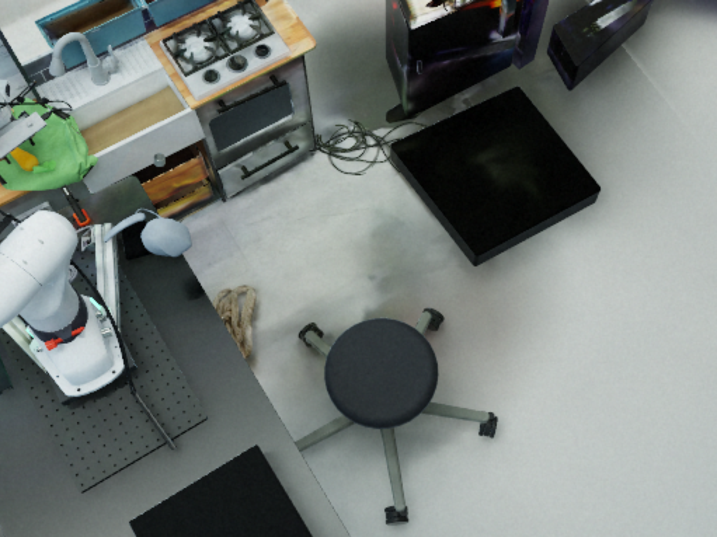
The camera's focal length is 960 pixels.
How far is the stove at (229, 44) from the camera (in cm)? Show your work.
Actual size ≈ 29.5 cm
Endpoints: (176, 71), (271, 23)
Size in the image = √((271 - 176)² + (71 - 23)²) = 106 px
Distance = focal length × actual size / size in the image = 960 × 29.5 / 106 = 267.2 cm
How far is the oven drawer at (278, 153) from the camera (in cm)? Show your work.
Actual size ≈ 33.4 cm
Endpoints: (221, 184), (312, 136)
Size in the image = √((312 - 221)² + (184 - 136)²) = 103 px
Distance = focal length × actual size / size in the image = 960 × 33.4 / 103 = 311.3 cm
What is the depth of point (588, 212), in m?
3.155
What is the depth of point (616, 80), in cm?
336.5
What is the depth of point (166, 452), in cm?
208.2
